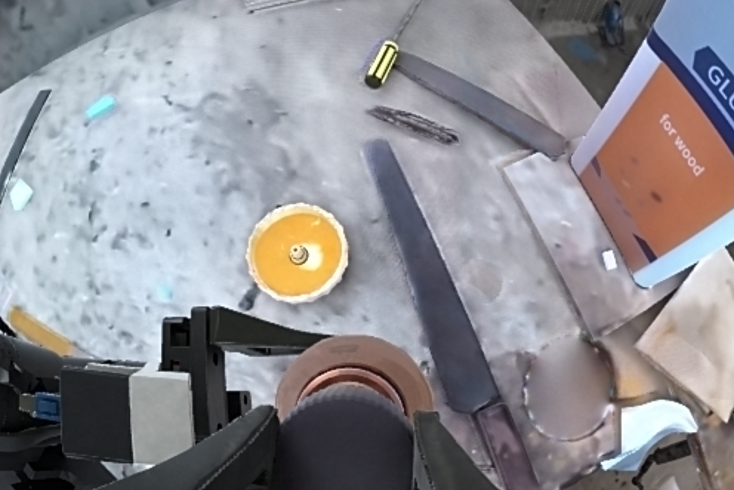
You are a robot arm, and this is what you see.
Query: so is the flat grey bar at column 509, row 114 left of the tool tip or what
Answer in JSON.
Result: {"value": false}
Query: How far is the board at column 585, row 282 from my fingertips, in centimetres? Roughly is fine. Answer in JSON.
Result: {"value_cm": 37}
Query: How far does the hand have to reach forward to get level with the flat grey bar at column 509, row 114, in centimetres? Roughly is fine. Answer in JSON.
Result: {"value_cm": 41}
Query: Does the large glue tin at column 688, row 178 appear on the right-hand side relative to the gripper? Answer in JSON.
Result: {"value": true}
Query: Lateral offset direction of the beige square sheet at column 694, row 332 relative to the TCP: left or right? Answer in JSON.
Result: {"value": "right"}
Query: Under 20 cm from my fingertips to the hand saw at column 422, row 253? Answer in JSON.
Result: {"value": false}
